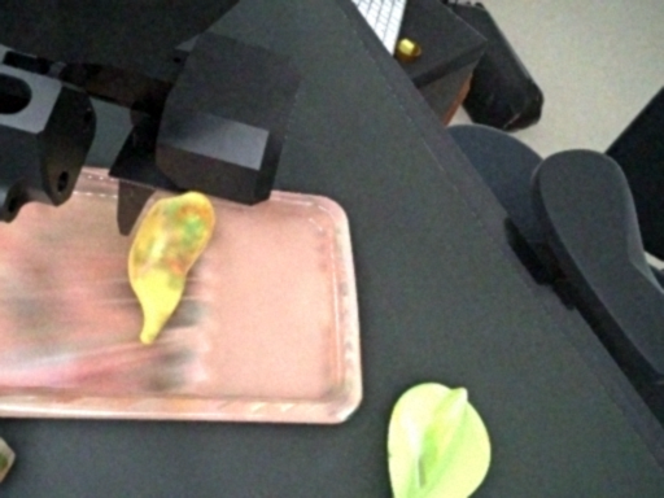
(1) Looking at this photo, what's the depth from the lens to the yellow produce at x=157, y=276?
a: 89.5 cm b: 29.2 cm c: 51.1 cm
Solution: b
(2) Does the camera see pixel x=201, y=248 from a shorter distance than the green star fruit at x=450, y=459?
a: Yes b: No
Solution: b
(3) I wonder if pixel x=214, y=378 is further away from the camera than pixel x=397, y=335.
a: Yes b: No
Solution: b
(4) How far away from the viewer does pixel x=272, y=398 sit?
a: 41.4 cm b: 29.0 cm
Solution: b
